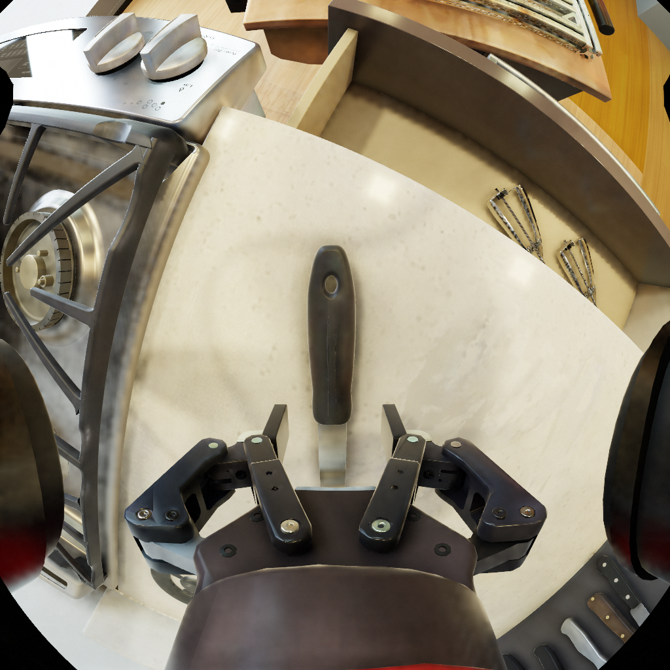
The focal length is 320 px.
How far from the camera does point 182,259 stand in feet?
0.677

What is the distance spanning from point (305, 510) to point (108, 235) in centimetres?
27.7

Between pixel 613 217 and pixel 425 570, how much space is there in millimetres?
487

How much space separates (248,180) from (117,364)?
0.548 feet

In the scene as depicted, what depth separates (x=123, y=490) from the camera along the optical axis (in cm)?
25.1

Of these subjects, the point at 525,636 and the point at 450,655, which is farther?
the point at 525,636

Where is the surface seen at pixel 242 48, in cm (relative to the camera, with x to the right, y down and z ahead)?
(-7.1, -21.9, 16.8)

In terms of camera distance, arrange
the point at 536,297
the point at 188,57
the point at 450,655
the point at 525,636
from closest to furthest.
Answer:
1. the point at 450,655
2. the point at 188,57
3. the point at 536,297
4. the point at 525,636

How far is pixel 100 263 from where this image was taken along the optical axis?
23.1cm

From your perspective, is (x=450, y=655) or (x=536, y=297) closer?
(x=450, y=655)

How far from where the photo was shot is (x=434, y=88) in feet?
0.926

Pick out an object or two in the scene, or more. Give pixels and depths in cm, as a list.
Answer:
- kitchen knife (602, 564): 26.8 cm
- range knob (184, 36): 13.8 cm
- black spatula (335, 385): 20.8 cm
- silver metal utensil (560, 255): 37.5 cm

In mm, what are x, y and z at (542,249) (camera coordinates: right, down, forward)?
(291, -120, 374)

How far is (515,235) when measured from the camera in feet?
1.200

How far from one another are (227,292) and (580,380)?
1.020 feet

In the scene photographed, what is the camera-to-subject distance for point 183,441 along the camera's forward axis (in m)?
0.237

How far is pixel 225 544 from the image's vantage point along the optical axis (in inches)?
2.97

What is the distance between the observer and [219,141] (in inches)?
7.43
